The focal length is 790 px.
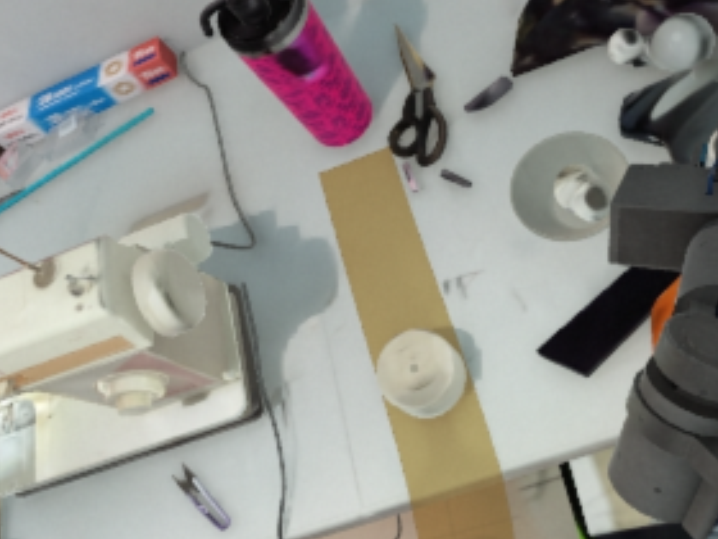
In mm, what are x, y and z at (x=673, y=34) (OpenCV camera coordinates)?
(346, -259, 845)

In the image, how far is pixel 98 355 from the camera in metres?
0.769

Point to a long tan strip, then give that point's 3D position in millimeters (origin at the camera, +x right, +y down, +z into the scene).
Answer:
(455,440), at (104, 183, 842)

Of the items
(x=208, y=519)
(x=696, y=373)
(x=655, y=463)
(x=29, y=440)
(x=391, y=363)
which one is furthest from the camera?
(x=29, y=440)

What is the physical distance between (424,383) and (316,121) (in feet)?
1.180

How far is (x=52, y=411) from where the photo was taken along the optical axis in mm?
977

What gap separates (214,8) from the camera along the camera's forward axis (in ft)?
2.813

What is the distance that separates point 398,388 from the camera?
2.742 feet

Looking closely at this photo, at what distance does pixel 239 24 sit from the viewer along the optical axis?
2.831 ft

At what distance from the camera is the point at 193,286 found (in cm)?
79.2

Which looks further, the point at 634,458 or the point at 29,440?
the point at 29,440

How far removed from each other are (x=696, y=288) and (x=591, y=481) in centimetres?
88.2

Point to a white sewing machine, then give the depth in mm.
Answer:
[14,373], 780 mm

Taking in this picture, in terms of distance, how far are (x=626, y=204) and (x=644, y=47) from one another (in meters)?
0.477

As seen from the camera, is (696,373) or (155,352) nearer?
(696,373)

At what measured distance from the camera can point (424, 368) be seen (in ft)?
2.732

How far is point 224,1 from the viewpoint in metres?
0.858

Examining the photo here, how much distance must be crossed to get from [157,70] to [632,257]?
0.873 metres

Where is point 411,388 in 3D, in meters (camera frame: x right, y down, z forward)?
(0.056, 0.126, 0.830)
